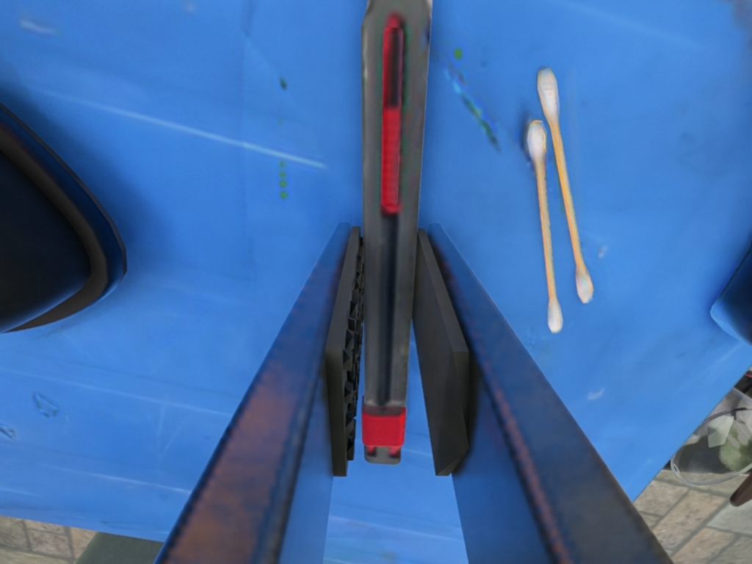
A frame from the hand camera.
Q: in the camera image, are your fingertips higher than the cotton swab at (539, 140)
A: No.
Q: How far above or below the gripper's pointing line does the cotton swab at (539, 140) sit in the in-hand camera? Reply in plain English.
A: In the eye-in-hand camera, the up/down gap between the gripper's aim and the cotton swab at (539, 140) is 3.1cm up.
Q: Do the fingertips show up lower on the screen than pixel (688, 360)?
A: No.
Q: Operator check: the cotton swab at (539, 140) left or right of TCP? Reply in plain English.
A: To center on the cotton swab at (539, 140), the arm must translate right.
